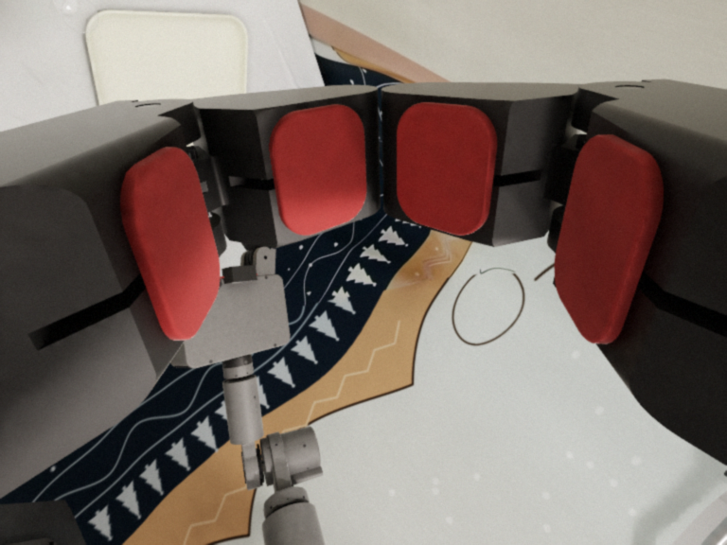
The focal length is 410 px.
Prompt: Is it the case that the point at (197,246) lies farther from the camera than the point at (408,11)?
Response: no

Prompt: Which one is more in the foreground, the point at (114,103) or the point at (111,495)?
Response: That would be the point at (114,103).

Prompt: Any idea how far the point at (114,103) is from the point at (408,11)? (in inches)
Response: ~18.5 inches

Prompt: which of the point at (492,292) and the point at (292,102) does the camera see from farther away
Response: The point at (492,292) is further away.

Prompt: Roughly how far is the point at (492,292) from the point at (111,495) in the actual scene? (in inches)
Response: My estimate is 33.1 inches.

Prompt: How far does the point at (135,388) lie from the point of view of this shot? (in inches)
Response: 2.7 inches or so.

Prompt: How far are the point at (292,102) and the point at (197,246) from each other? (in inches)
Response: Around 1.9 inches.

